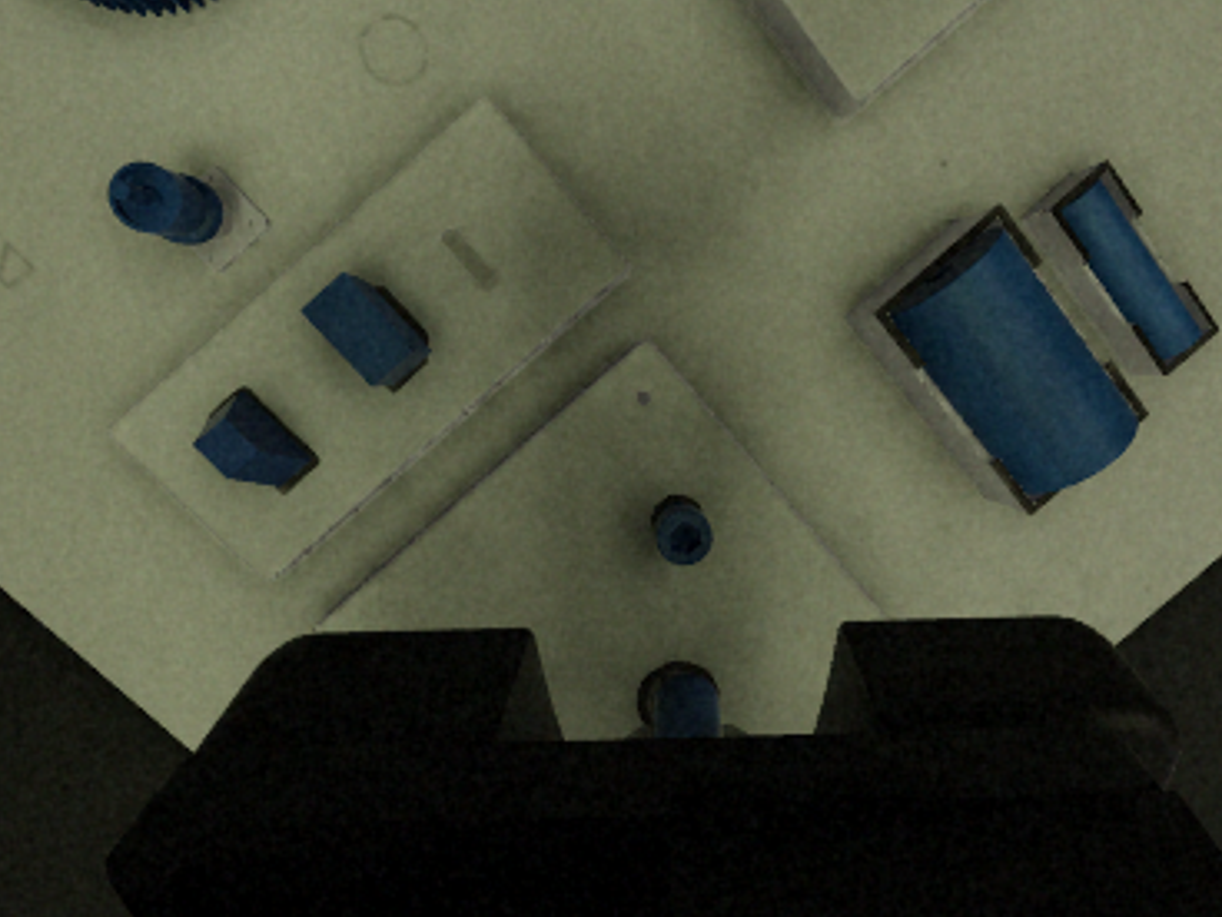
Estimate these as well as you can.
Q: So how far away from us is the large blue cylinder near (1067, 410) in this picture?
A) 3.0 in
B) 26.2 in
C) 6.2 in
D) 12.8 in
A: C
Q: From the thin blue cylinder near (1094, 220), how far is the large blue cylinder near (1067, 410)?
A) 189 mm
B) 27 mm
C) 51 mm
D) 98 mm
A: C
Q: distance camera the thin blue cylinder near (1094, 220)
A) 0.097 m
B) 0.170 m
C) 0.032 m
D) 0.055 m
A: B
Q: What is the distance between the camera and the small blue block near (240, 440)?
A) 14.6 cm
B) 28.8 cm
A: A
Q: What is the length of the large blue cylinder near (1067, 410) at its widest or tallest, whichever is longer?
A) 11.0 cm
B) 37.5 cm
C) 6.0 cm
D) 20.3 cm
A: C
